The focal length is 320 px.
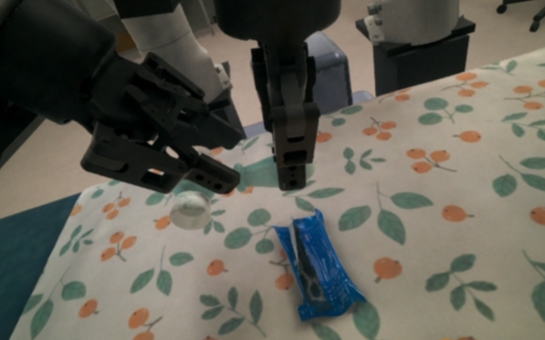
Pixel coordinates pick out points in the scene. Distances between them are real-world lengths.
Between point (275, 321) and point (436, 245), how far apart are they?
0.18 metres

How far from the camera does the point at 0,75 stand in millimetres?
178

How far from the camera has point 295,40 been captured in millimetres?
169

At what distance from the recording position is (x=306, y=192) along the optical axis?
42.6 centimetres

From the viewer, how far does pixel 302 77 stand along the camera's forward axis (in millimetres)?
178

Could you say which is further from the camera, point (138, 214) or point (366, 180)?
point (138, 214)

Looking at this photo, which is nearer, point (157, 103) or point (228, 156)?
point (157, 103)

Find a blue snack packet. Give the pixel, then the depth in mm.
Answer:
[296, 240], 334 mm

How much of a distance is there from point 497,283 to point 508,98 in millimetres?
296

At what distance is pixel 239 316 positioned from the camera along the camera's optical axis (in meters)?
0.33

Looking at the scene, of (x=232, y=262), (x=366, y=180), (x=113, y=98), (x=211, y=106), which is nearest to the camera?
(x=113, y=98)

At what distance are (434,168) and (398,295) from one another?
0.581ft

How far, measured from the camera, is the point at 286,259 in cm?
36.0

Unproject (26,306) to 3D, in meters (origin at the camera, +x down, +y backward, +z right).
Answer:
(0.176, -0.406, -0.316)

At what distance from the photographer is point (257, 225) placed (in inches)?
15.98

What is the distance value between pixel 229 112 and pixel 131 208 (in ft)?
1.03

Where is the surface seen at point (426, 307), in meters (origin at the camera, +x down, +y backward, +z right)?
(0.122, -0.287, 0.137)

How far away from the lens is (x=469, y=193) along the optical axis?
0.36 meters
